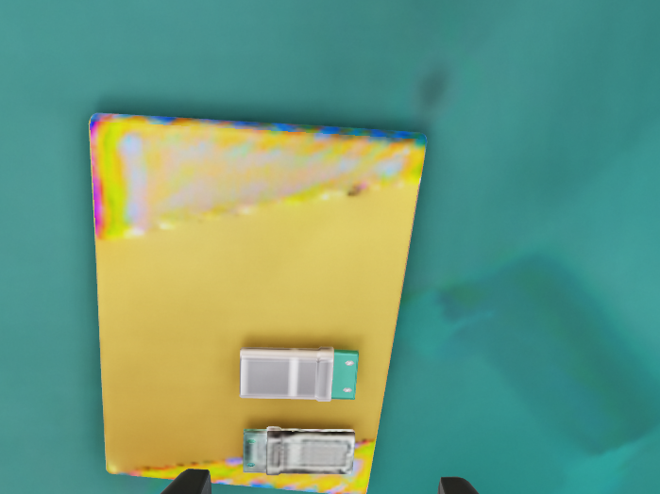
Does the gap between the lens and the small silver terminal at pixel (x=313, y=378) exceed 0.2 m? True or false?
false

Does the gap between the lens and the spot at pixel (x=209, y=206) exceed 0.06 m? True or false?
true

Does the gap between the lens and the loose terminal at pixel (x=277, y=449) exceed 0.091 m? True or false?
true

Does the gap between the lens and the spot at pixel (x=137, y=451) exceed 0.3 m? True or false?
false

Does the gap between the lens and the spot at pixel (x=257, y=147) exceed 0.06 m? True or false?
true

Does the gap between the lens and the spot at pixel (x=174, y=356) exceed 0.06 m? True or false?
true

